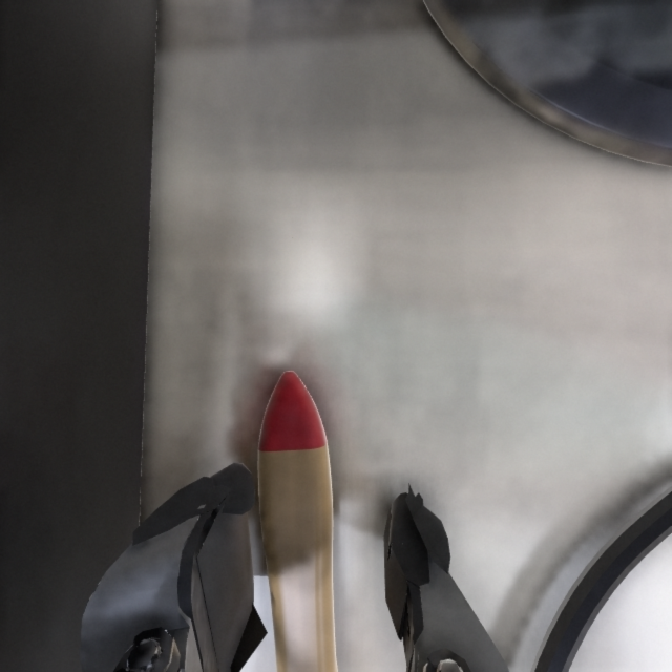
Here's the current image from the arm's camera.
Is the camera closer to the paint brush at 294,551 than to pixel 180,213? Format: JSON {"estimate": true}
Can you tell if the long black cable at 564,650 is more than 5 cm away from the camera? Format: JSON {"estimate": true}
Checking: how far is pixel 278,321 from my camera right now (cm)? Format: JSON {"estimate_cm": 11.8}
How far does pixel 191,531 lie from the point of view of this shot (cm)? Format: JSON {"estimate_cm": 7.0}
How far is pixel 303,398 from where the picture was taken (cm)? Format: JSON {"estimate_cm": 10.5}
does the camera sit more than 6 cm from pixel 30,548
Format: JSON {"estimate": true}
